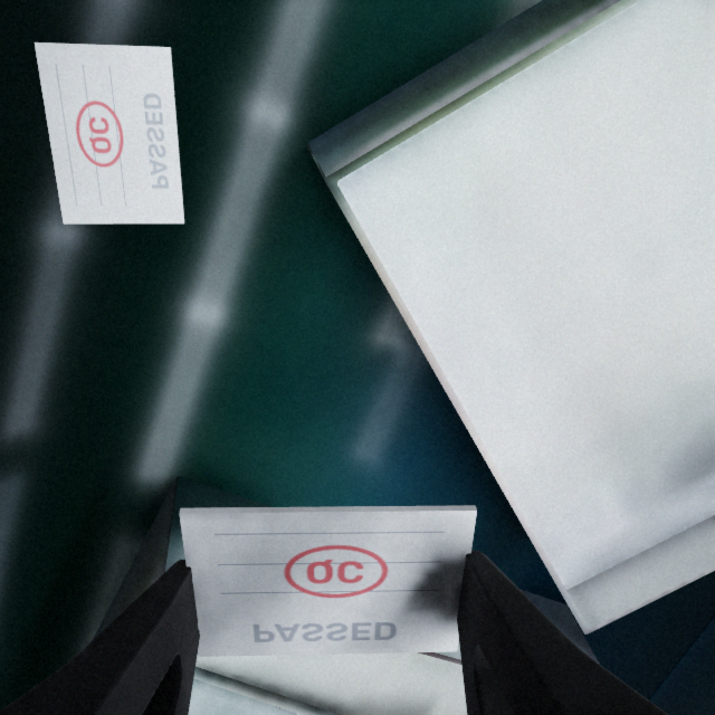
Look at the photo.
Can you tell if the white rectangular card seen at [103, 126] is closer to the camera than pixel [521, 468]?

Yes

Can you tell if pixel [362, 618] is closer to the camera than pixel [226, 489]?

Yes

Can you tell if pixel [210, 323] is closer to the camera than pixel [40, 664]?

Yes

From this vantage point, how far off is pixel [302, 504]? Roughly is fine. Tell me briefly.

Depth: 0.24 m.

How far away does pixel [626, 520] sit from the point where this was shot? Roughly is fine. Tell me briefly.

Depth: 0.23 m.

